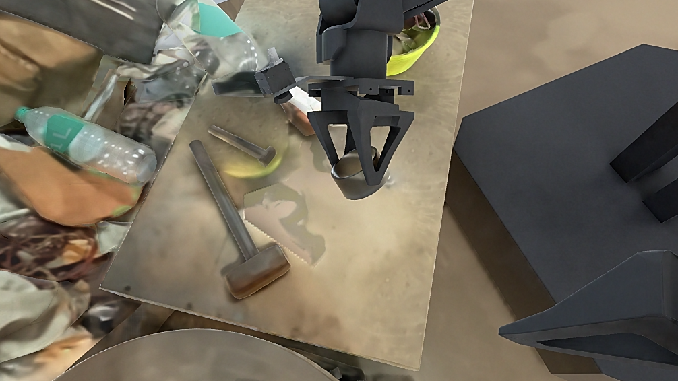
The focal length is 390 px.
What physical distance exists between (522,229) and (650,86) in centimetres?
47.5

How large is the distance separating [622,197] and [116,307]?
96.2cm

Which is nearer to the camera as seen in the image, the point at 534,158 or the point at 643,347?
the point at 643,347

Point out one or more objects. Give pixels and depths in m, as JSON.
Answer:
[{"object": "grey ring", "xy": [347, 165], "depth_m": 0.431}, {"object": "hammer", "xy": [270, 270], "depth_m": 0.558}, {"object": "clear water bottle", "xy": [64, 126], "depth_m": 0.711}, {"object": "beige rag", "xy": [52, 322], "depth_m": 0.556}, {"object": "orange cloth", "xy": [71, 198], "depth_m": 0.689}]

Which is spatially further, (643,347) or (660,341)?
(643,347)

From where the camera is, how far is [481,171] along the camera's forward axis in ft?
2.661

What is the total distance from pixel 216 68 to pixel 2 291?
47.4 centimetres

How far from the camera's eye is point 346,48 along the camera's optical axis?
360 mm

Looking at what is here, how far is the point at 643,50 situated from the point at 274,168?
0.911 metres

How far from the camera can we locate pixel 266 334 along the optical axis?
94.7 cm

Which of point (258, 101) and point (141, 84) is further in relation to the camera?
point (141, 84)

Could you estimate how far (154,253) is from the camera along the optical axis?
0.625 m

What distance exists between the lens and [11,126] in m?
0.885

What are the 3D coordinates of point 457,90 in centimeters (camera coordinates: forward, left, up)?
(71.3, -22.0, 18.5)

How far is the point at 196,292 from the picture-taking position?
0.591 meters

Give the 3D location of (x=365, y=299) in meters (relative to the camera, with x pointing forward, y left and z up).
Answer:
(0.564, -0.039, -0.159)

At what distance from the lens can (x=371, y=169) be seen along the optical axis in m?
0.376

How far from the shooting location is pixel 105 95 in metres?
0.766
